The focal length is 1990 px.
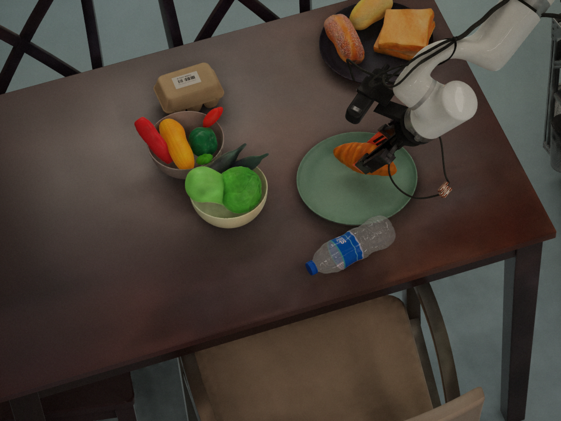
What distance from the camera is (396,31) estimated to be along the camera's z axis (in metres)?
4.547

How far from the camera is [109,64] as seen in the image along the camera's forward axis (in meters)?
5.638

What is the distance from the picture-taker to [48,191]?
14.353ft

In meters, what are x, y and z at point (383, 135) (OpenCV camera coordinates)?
(0.220, -0.161, 4.270)

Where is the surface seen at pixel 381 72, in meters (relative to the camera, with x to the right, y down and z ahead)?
(0.211, -0.288, 4.145)

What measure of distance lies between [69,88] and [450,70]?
87.2 centimetres

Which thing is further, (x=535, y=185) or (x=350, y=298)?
(x=535, y=185)

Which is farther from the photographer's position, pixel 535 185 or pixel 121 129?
pixel 535 185

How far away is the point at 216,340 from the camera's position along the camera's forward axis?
4.186 metres

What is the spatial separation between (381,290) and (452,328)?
810 millimetres

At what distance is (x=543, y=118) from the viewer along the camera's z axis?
5.424 meters

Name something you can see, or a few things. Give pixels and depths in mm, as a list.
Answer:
- clear water bottle (343, 256): 4149 mm
- dining chair (18, 44): 4783 mm
- sliced toast bread (399, 29): 4550 mm
- beige box-shaped container (184, 85): 4450 mm
- sugared bread roll (341, 32): 4530 mm
- toy cabbage (235, 180): 4230 mm

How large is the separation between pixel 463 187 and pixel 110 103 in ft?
2.736

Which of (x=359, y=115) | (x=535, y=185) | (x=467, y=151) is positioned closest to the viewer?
(x=359, y=115)

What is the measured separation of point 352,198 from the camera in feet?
14.137

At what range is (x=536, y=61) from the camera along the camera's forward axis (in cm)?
555.5

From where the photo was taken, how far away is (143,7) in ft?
18.933

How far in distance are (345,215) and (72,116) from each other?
688mm
